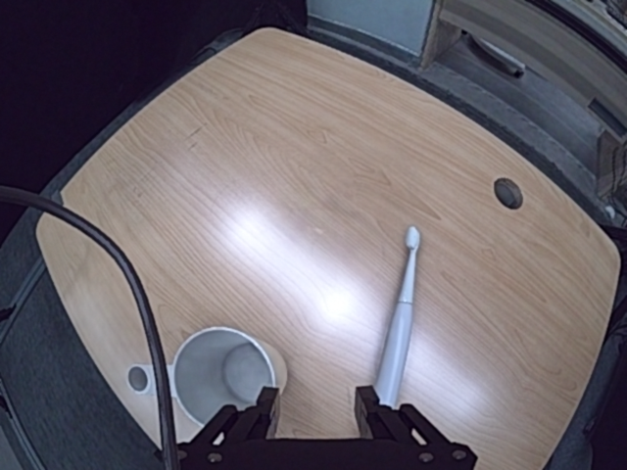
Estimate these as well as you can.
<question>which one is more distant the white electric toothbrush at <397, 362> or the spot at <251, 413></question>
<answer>the white electric toothbrush at <397, 362></answer>
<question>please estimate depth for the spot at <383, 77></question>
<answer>approx. 40.6 cm</answer>
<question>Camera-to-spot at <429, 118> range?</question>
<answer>approx. 37.0 cm</answer>
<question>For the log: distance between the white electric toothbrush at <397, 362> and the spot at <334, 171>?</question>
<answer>approx. 22.2 cm</answer>
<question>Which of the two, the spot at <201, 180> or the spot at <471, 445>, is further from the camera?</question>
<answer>the spot at <201, 180></answer>
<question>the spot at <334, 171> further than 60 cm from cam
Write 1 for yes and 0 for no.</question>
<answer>0</answer>
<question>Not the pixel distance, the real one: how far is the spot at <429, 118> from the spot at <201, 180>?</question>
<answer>approx. 32.4 cm</answer>
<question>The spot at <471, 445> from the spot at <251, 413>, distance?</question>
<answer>approx. 26.7 cm</answer>
